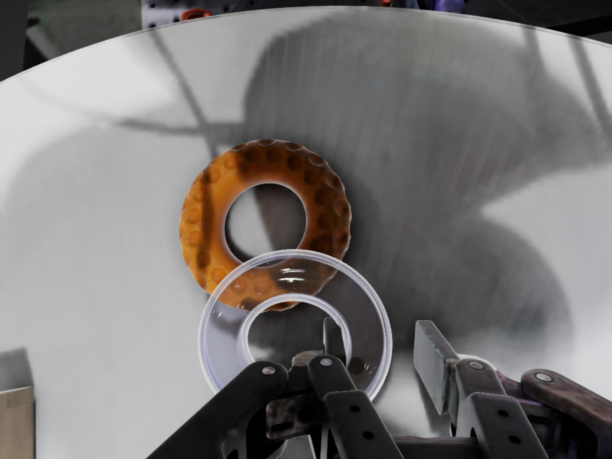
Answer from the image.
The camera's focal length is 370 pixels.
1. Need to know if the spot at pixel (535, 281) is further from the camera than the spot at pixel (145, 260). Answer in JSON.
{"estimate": false}
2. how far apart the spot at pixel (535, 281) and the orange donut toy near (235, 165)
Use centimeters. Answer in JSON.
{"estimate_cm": 15.4}
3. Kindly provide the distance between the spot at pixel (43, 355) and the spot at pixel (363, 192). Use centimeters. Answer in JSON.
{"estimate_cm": 19.9}
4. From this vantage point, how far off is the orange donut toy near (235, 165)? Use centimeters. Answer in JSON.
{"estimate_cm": 18.6}
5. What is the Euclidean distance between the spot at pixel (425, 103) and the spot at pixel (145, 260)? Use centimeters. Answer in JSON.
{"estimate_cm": 17.6}
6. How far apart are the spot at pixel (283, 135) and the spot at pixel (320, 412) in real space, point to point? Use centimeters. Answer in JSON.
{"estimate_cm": 14.5}
